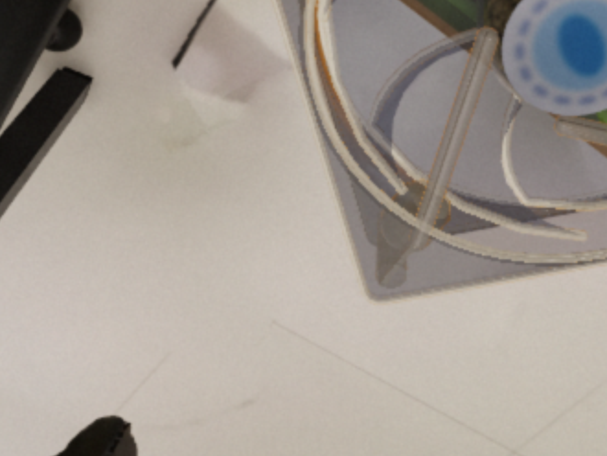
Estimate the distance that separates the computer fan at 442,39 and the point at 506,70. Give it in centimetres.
~1.6cm
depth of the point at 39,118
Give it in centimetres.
~101.4cm
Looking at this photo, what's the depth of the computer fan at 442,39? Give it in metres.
~0.166m
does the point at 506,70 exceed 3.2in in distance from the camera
yes
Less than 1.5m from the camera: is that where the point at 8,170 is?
yes
